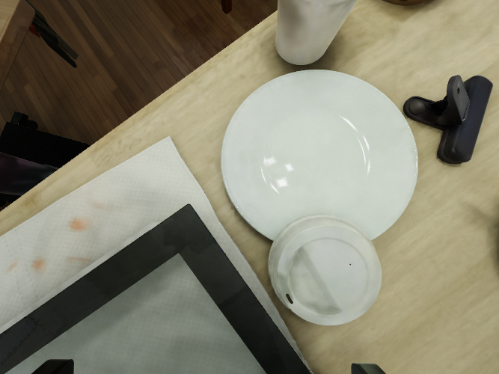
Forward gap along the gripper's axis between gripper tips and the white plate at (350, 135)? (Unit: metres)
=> About 0.109 m.
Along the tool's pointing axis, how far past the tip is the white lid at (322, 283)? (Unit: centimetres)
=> About 7.7 cm.
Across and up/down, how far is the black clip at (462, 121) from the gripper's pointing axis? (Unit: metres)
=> Right: 0.218 m and up: 0.136 m.
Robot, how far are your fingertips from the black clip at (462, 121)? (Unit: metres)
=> About 0.272 m.
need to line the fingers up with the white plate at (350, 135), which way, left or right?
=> Right.
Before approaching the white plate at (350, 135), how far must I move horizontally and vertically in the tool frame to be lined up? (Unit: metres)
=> Right: 0.129 m and up: 0.130 m.
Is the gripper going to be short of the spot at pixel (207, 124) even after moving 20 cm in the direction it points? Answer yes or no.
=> No.
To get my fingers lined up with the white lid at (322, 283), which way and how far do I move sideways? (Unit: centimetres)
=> Right: 8.1 cm.
